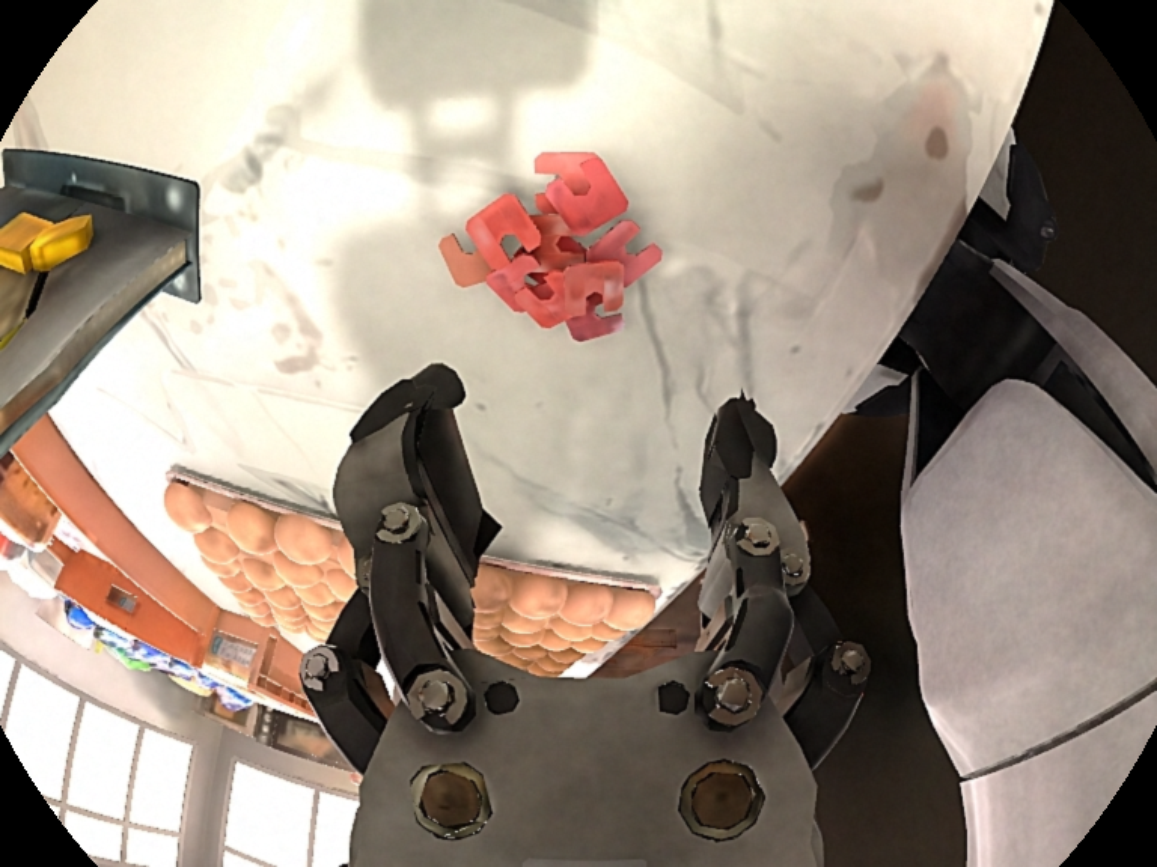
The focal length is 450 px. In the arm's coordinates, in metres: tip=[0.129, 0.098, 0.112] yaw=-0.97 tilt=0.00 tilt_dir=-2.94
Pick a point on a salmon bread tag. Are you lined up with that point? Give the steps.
Salmon bread tag: pixel (463, 265)
Spot straight below the gripper: (588, 302)
Error right in the image ≈ -0.048 m
Error up in the image ≈ 0.020 m
Image right, in the arm's axes = (cos(yaw), sin(yaw)) = (cos(-0.97), sin(-0.97)) = (0.565, -0.825)
Image up, in the arm's axes = (-sin(yaw), cos(yaw)) = (0.825, 0.565)
Move = error right × image right + error up × image up = -0.048 × (0.565, -0.825) + 0.020 × (0.825, 0.565) = (-0.011, 0.051) m
Target = tip + move = (0.129, 0.098) + (-0.011, 0.051) = (0.118, 0.149) m
Length of the move = √((-0.011)² + 0.051²) = 0.052 m
Lined up (within 0.02 m)? 0.052 ≥ 0.02, so no
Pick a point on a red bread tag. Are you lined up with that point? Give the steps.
Red bread tag: pixel (579, 209)
Spot straight below the gripper: (588, 302)
Error right in the image ≈ -0.003 m
Error up in the image ≈ 0.041 m
Image right, in the arm's axes = (cos(yaw), sin(yaw)) = (cos(-0.97), sin(-0.97)) = (0.565, -0.825)
Image up, in the arm's axes = (-sin(yaw), cos(yaw)) = (0.825, 0.565)
Move = error right × image right + error up × image up = -0.003 × (0.565, -0.825) + 0.041 × (0.825, 0.565) = (0.032, 0.026) m
Target = tip + move = (0.129, 0.098) + (0.032, 0.026) = (0.161, 0.124) m
Length of the move = √(0.032² + 0.026²) = 0.041 m
Lined up (within 0.02 m)? 0.041 ≥ 0.02, so no
